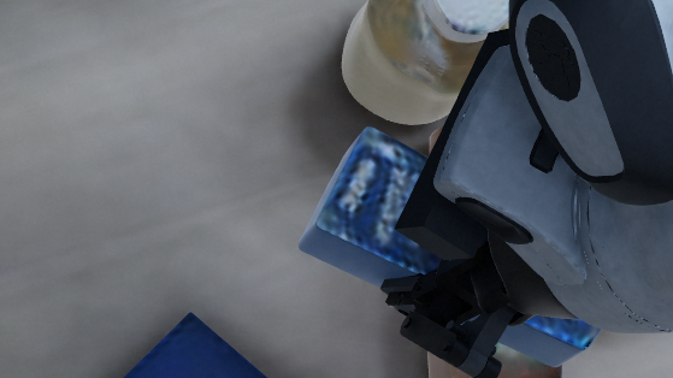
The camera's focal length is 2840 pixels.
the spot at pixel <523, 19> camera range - 101 centimeters.
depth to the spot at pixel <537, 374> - 137 centimeters.
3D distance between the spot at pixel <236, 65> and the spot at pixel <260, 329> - 13 centimeters.
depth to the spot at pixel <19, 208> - 139 centimeters.
